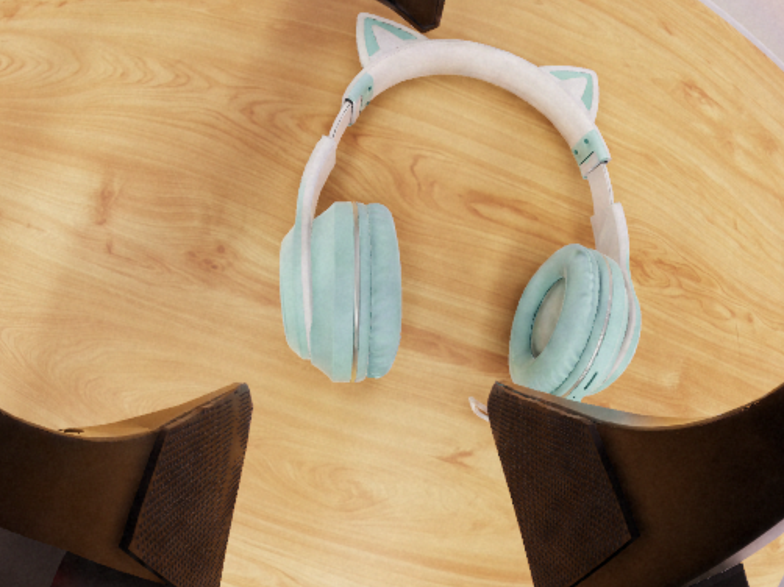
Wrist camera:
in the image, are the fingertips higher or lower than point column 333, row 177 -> In the image, the fingertips appear lower than point column 333, row 177.
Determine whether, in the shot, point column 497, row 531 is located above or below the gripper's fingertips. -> Point column 497, row 531 appears below the gripper's fingertips in the shot.
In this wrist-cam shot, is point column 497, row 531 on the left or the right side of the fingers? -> Right, that's it.
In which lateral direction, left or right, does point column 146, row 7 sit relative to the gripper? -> My answer: left.
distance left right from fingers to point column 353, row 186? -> Should be 0.6 centimetres left.
